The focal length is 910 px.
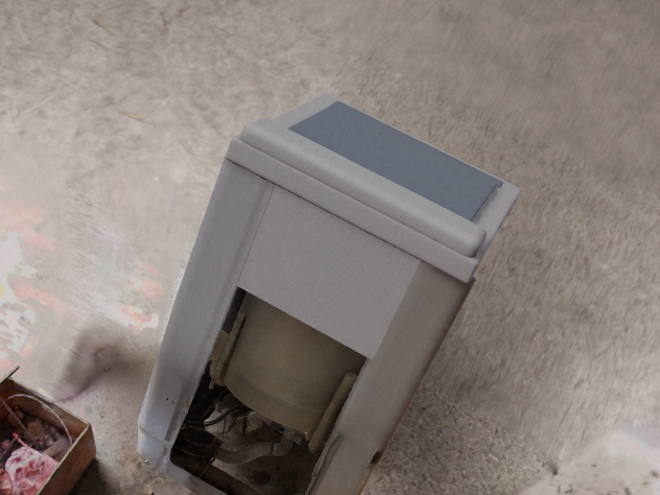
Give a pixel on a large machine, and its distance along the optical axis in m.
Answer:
[311, 297], 1.953 m

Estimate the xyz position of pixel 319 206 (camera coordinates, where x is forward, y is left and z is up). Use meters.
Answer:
(1.876, 0.023, 0.085)

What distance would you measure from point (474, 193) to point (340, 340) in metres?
0.469

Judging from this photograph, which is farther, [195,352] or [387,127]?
[387,127]

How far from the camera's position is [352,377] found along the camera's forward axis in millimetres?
2139

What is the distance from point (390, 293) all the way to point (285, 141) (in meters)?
0.382

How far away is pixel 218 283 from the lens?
2.023 m

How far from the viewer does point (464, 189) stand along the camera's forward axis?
2097mm

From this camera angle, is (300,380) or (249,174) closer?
(249,174)

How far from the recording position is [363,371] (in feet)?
6.466

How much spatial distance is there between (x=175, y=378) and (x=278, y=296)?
37.0 centimetres

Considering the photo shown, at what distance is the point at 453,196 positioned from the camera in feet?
6.658

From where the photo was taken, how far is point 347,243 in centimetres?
188.5

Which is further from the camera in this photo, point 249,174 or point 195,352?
point 195,352

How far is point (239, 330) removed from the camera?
2226 mm

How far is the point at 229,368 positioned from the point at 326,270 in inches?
19.53

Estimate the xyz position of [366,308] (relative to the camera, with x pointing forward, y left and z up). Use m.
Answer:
(1.917, -0.076, -0.129)

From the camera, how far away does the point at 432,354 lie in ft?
6.296
